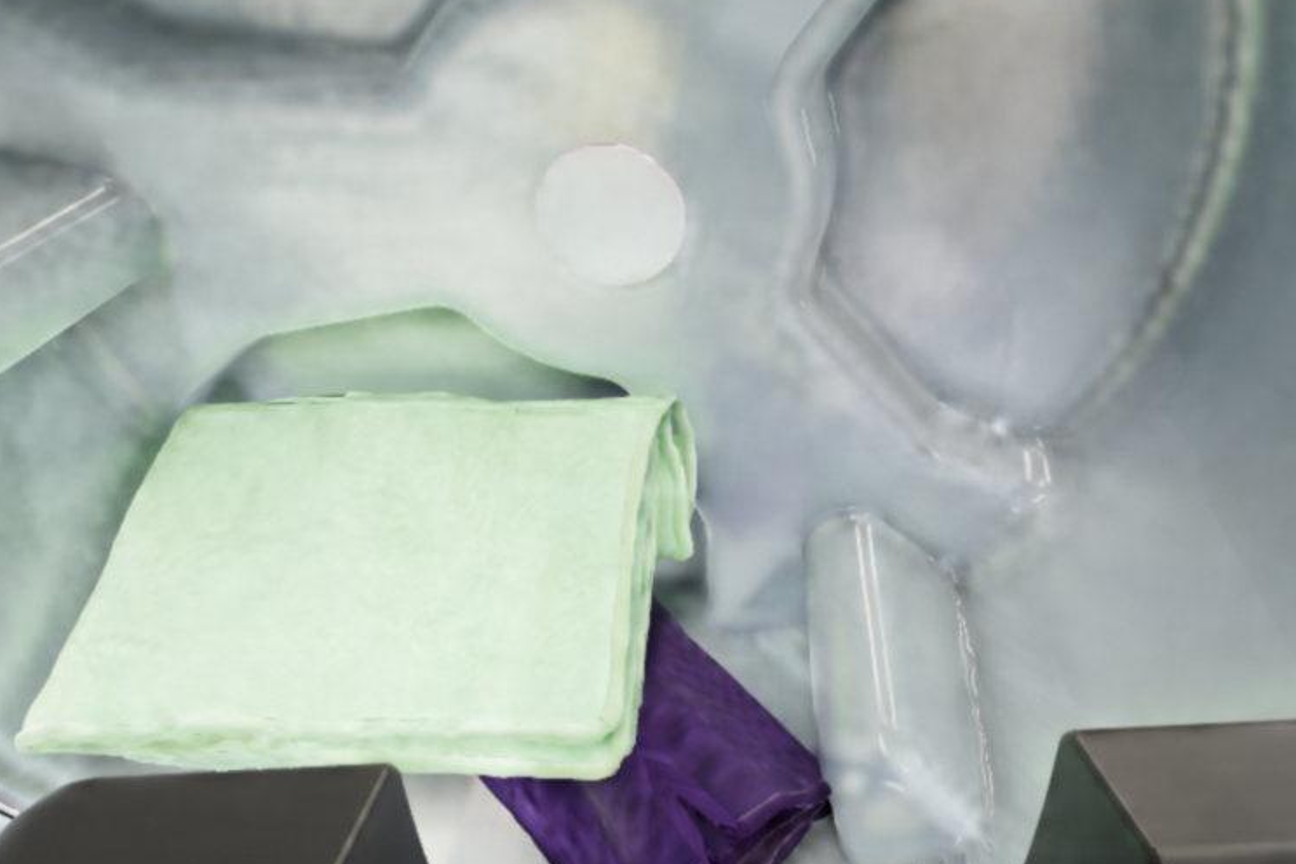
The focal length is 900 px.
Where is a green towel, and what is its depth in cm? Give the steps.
Location: (312, 521)
Edge pixels: (103, 572), (651, 587)
Size in pixels = √((651 − 103)² + (587 − 572)²) = 548 px
True size ≈ 9.6 cm
Distance = focal length × true size / size in pixels = 900 × 9.6 / 548 = 15.8 cm
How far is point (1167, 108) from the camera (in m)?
0.156
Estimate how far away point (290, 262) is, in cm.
16.6
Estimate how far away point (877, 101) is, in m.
0.158
